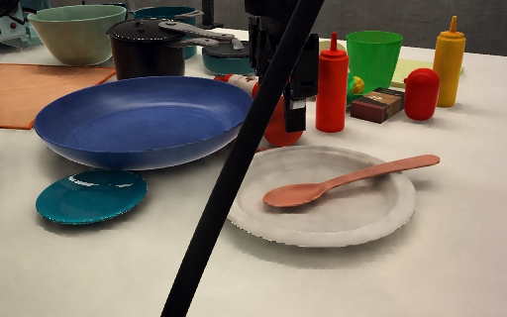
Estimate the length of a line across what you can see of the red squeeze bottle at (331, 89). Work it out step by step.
True size ≈ 11.5 cm
Edges: (329, 132), (335, 32)
Apparent size = √((335 − 329)² + (132 − 32)²) = 100 px
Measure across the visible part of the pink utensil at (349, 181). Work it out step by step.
True size ≈ 16.8 cm
Edges: (263, 202), (439, 161)
Apparent size = √((439 − 263)² + (202 − 161)²) = 181 px
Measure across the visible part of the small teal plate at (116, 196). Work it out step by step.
True size ≈ 9.7 cm
Edges: (35, 207), (146, 185)
Apparent size = √((146 − 35)² + (207 − 185)²) = 113 px
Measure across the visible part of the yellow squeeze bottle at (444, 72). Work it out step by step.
True size ≈ 11.7 cm
Edges: (439, 107), (455, 15)
Apparent size = √((455 − 439)² + (107 − 15)²) = 93 px
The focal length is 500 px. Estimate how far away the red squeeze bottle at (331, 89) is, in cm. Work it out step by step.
Depth = focal length × true size / apparent size = 500 × 11.5 / 100 = 57.5 cm
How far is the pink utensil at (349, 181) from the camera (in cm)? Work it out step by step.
Depth = focal length × true size / apparent size = 500 × 16.8 / 181 = 46.4 cm
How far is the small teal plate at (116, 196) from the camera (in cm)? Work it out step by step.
Depth = focal length × true size / apparent size = 500 × 9.7 / 113 = 42.9 cm
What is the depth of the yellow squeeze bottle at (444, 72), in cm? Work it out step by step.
Depth = focal length × true size / apparent size = 500 × 11.7 / 93 = 62.9 cm
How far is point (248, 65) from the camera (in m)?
0.807
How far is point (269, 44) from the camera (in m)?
0.510
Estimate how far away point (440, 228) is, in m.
0.414
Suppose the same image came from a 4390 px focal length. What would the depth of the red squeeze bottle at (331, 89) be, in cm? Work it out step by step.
Depth = focal length × true size / apparent size = 4390 × 11.5 / 100 = 504.9 cm
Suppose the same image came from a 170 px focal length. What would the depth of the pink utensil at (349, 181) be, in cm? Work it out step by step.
Depth = focal length × true size / apparent size = 170 × 16.8 / 181 = 15.8 cm
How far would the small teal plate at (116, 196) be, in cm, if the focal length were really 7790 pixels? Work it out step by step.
Depth = focal length × true size / apparent size = 7790 × 9.7 / 113 = 668.7 cm
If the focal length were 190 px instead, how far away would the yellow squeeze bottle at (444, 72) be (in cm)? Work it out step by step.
Depth = focal length × true size / apparent size = 190 × 11.7 / 93 = 23.9 cm
